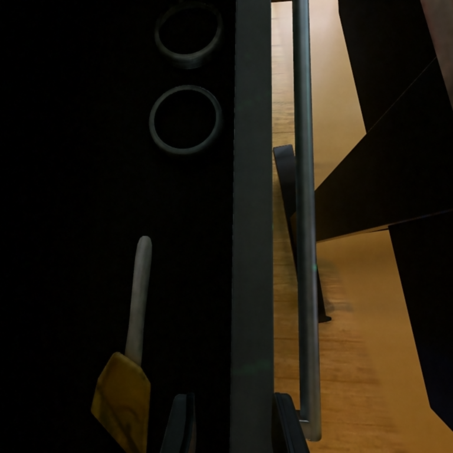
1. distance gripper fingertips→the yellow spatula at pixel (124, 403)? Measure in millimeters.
approx 232 millimeters
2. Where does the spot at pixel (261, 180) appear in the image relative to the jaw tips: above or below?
In the image, the spot at pixel (261, 180) is above the jaw tips.
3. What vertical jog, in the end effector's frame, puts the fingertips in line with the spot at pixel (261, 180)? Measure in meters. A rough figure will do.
In the tool frame, the vertical correction needed to align with the spot at pixel (261, 180) is 0.09 meters up.
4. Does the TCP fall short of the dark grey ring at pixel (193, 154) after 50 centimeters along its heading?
No
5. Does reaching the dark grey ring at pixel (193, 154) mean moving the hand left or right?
Going by the photo, left.
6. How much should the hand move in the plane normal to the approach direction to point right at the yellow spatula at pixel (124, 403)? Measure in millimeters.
You'd move 110 millimeters left and 138 millimeters down.
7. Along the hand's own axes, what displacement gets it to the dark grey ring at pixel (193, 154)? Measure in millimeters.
Go 41 millimeters left, 123 millimeters up and 213 millimeters forward.
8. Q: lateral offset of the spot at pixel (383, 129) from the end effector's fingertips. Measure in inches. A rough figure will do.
Close to 6 inches right.
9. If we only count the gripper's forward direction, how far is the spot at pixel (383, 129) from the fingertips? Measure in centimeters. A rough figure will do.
Roughly 16 centimeters.
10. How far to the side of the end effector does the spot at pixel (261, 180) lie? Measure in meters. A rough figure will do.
Around 0.02 meters right.
